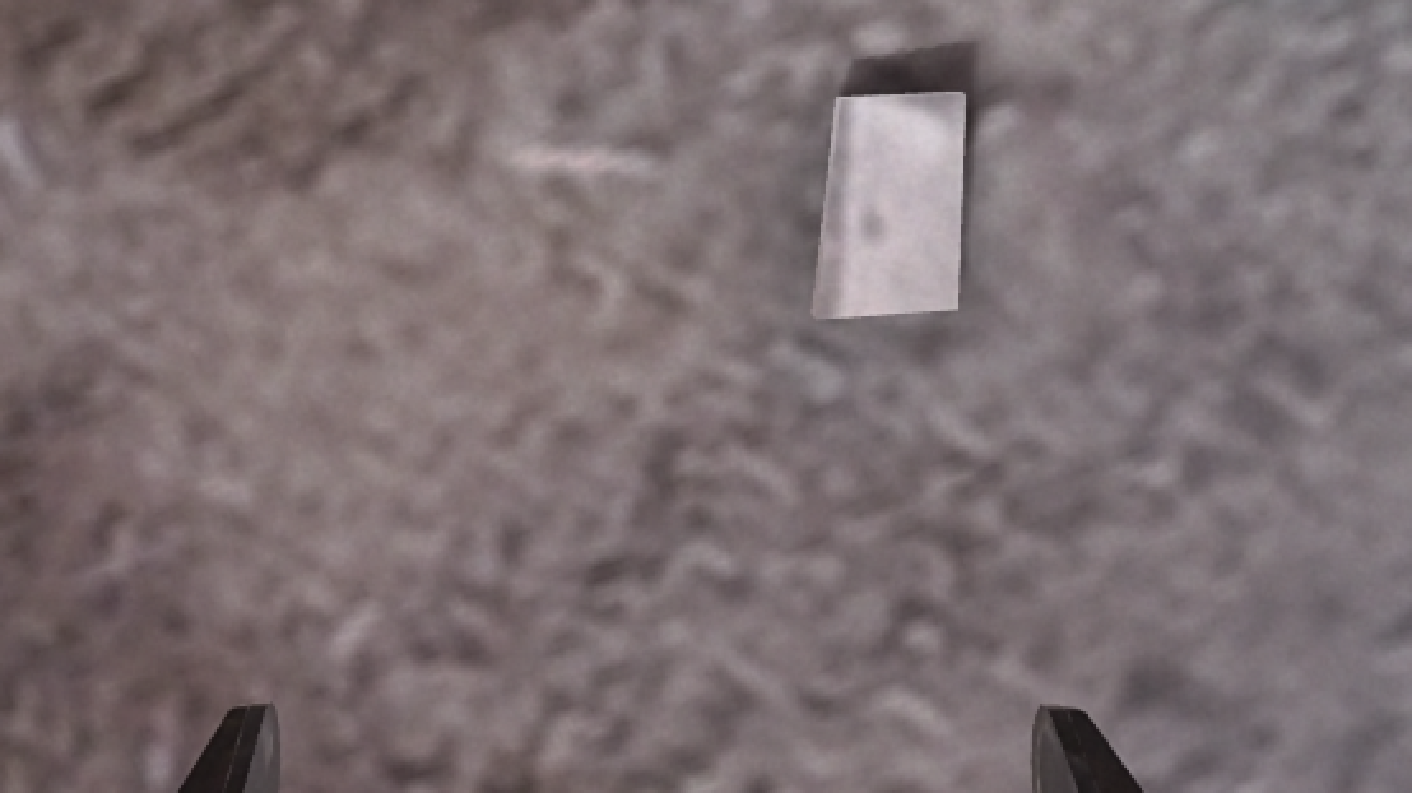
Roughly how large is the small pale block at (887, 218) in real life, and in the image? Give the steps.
True size ~ 2.5 cm
Edges: (884, 313), (892, 94)
Size in pixels = sqrt((892 - 884)**2 + (313 - 94)**2) = 219 px
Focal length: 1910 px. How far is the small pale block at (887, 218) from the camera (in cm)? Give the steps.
Distance from the camera = focal length * true size / size in pixels = 1910 * 2.5 / 219 = 21.8 cm
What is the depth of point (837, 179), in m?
0.22
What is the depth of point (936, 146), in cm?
21.6
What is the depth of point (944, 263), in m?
0.22
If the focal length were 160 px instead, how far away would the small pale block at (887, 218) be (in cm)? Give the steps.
Distance from the camera = focal length * true size / size in pixels = 160 * 2.5 / 219 = 1.8 cm
